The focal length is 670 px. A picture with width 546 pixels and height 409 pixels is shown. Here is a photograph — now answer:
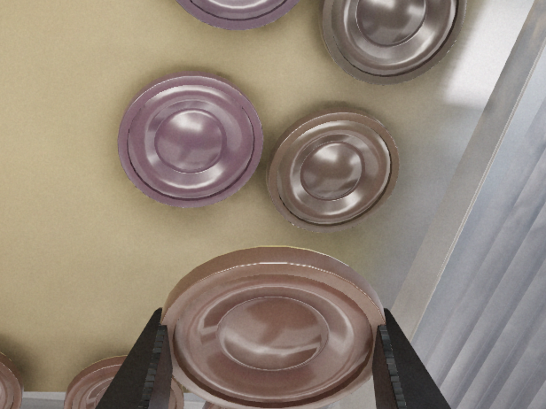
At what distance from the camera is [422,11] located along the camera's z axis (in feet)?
0.48

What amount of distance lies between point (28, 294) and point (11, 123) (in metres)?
0.05

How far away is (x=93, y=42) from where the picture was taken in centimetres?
14.7

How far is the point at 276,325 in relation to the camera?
0.312 ft

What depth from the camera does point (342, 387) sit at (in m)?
0.10

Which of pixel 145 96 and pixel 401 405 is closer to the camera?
pixel 401 405

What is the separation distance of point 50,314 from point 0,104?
2.38 inches

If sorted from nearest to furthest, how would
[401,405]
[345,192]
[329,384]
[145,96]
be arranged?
[401,405] → [329,384] → [145,96] → [345,192]

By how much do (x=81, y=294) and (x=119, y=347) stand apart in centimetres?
2.1

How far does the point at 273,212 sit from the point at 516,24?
3.01 inches

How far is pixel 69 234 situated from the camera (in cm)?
16.9

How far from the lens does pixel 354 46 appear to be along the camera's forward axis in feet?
0.48

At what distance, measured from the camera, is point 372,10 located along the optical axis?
14.5cm

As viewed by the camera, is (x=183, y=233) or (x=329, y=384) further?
(x=183, y=233)

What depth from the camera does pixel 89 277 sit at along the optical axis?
17.7 cm

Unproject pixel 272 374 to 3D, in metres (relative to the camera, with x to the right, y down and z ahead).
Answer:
(0.000, 0.026, 0.103)

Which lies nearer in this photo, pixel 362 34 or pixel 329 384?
pixel 329 384

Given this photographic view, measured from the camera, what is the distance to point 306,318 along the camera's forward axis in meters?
0.10

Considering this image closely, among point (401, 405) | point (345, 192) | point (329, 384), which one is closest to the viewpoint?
point (401, 405)

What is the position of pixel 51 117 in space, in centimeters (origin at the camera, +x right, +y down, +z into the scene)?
(-5.1, -2.0, 15.3)

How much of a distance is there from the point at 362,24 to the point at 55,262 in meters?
0.10

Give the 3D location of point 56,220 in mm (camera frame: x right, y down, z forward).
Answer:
(-54, 4, 167)

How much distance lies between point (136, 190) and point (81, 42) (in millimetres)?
39
